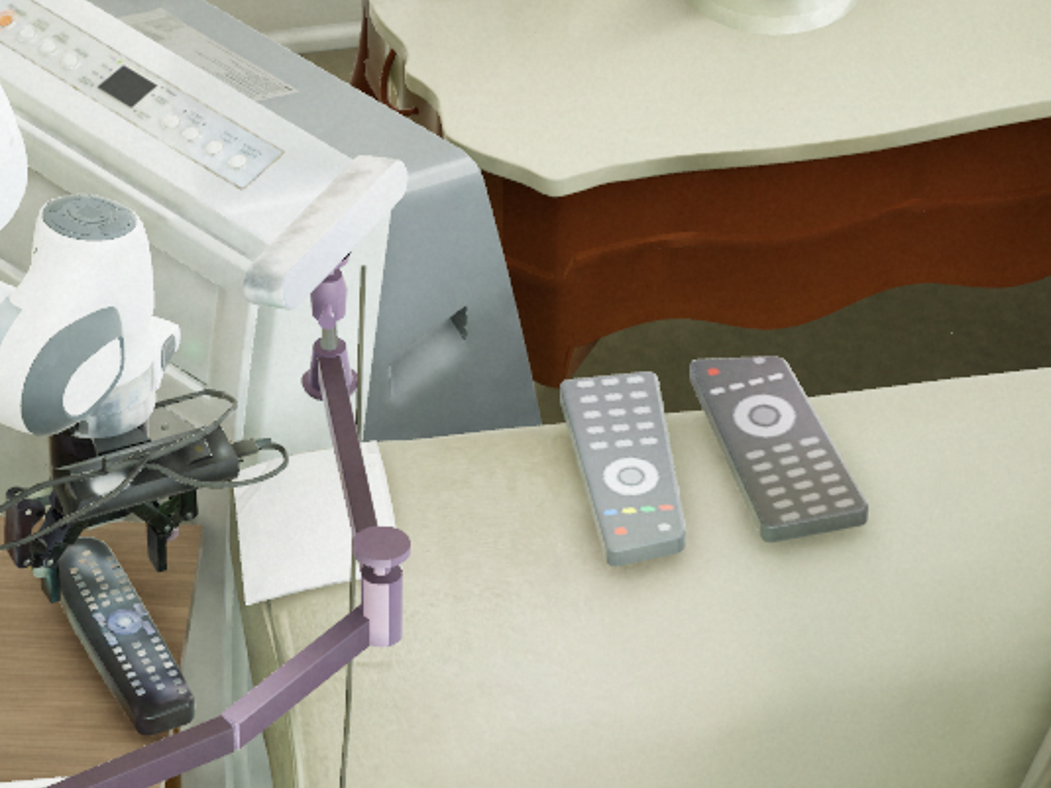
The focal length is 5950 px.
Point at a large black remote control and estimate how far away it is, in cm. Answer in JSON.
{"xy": [138, 643], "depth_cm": 448.0}
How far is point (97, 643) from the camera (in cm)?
448.5
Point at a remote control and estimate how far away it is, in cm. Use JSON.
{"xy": [621, 507], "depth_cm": 439.1}
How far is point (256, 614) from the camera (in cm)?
442.9
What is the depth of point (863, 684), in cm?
442.0
